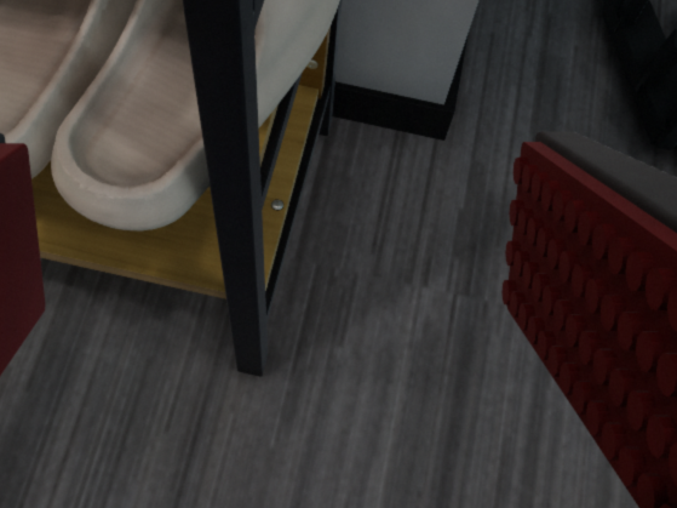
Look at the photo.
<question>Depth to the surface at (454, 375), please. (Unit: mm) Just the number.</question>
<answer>813</answer>
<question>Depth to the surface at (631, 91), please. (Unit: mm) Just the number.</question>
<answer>967</answer>
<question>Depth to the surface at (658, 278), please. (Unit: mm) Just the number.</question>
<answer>63</answer>
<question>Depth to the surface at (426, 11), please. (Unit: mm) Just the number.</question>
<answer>777</answer>
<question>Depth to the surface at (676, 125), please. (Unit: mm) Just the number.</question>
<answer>898</answer>
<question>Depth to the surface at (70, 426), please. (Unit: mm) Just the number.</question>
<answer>759</answer>
